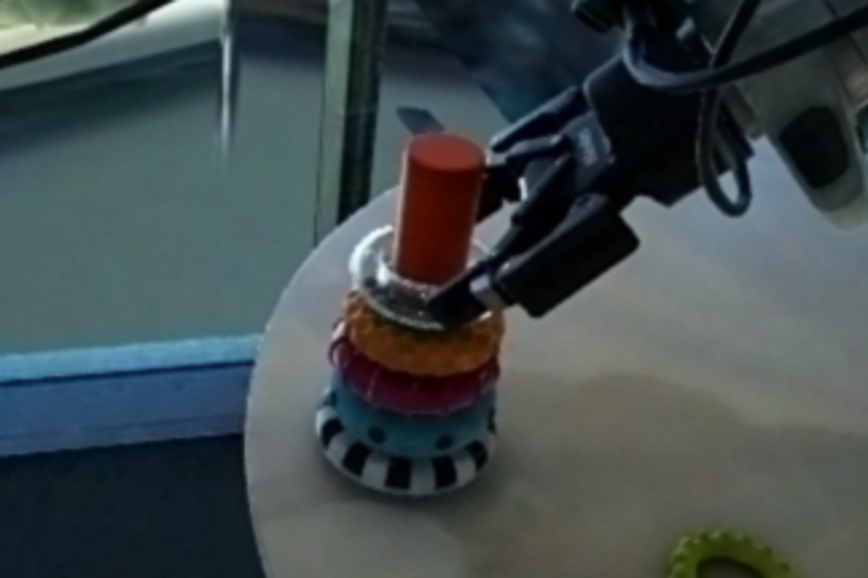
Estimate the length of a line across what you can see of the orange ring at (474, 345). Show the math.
Physical span: about 8.2 cm
Edges: (344, 325), (497, 350)
Span in the image = sqrt((497 - 344)^2 + (350 - 325)^2) = 155 px
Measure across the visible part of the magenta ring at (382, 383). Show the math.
Physical span: about 8.7 cm
Edges: (330, 358), (488, 388)
Span in the image = sqrt((488 - 330)^2 + (388 - 358)^2) = 161 px
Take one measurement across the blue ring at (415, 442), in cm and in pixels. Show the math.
Physical span: about 9.0 cm
Edges: (331, 408), (491, 424)
Span in the image = sqrt((491 - 331)^2 + (424 - 408)^2) = 161 px
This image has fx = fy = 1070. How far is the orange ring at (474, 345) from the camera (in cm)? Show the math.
Depth = focal length * physical span / span in the image = 1070 * 8.2 / 155 = 56.6 cm
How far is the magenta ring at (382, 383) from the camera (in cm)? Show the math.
Depth = focal length * physical span / span in the image = 1070 * 8.7 / 161 = 57.8 cm
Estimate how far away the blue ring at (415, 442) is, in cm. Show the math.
Depth = focal length * physical span / span in the image = 1070 * 9.0 / 161 = 59.8 cm
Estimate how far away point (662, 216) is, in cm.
89.2
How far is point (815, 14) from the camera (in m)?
0.439
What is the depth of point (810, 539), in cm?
60.5
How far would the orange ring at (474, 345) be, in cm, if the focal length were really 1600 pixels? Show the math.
Depth = focal length * physical span / span in the image = 1600 * 8.2 / 155 = 84.6 cm
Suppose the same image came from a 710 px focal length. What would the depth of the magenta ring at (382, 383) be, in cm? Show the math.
Depth = focal length * physical span / span in the image = 710 * 8.7 / 161 = 38.4 cm
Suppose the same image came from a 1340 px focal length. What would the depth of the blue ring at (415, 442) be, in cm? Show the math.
Depth = focal length * physical span / span in the image = 1340 * 9.0 / 161 = 74.9 cm
